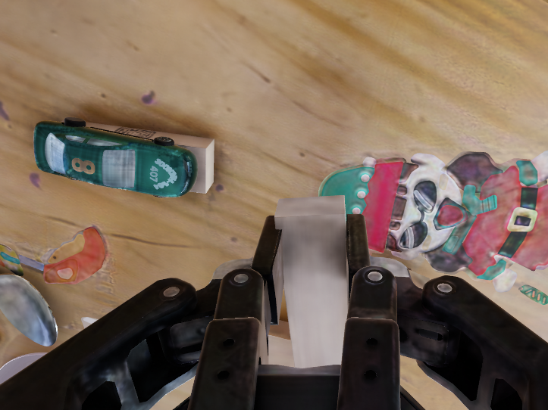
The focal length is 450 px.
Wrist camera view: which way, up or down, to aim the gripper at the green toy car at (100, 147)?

up

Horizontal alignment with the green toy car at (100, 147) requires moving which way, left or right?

left

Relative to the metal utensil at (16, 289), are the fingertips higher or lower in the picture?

higher

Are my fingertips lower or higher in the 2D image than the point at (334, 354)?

higher

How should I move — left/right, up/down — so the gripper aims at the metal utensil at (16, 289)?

left: 0.185 metres / down: 0.081 metres

